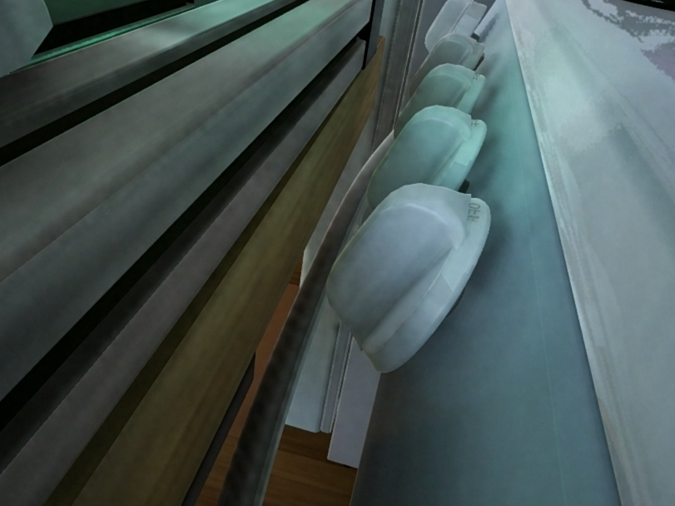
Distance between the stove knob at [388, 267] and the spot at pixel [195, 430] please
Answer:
~2.3 in.
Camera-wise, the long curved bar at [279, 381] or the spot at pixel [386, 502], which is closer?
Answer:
The spot at pixel [386, 502].
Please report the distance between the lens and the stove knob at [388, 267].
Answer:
~5.5 in.
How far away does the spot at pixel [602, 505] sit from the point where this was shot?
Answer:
~2.5 in.
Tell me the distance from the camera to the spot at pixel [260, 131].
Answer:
~4.8 in.
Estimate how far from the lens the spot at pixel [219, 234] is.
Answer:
~4.4 in.
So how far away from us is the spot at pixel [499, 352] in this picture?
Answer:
~4.2 in.
